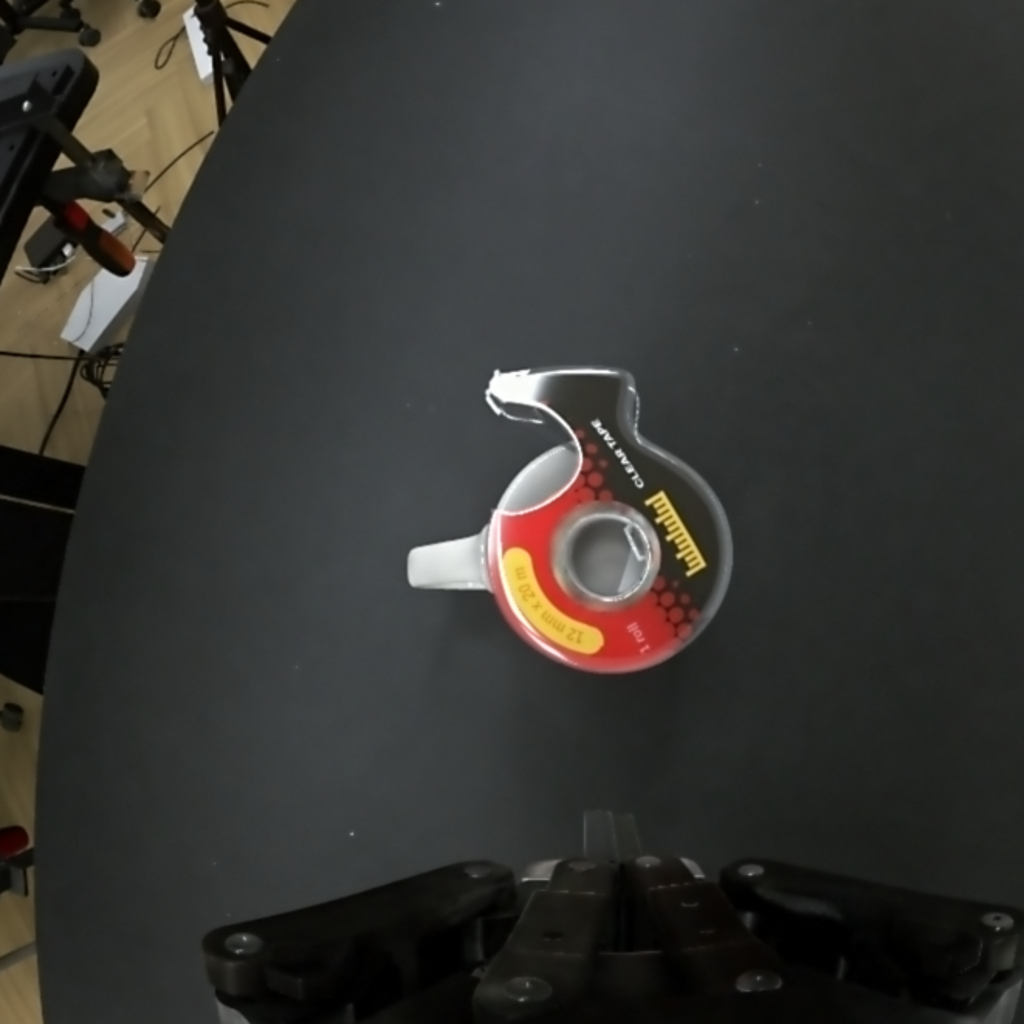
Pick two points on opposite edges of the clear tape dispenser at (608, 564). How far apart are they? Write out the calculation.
Real size ≈ 8.6 cm
Edges: (608, 367), (608, 673)
Size in the image = 673 - 367 = 306 px
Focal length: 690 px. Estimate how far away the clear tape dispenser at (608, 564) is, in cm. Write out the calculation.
Depth = focal length × real size / size in the image = 690 × 8.6 / 306 = 19.4 cm
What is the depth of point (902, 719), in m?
0.320
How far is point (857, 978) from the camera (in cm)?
9.4
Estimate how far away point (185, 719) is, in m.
0.325
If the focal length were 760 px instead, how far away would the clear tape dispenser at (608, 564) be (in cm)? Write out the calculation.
Depth = focal length × real size / size in the image = 760 × 8.6 / 306 = 21.4 cm
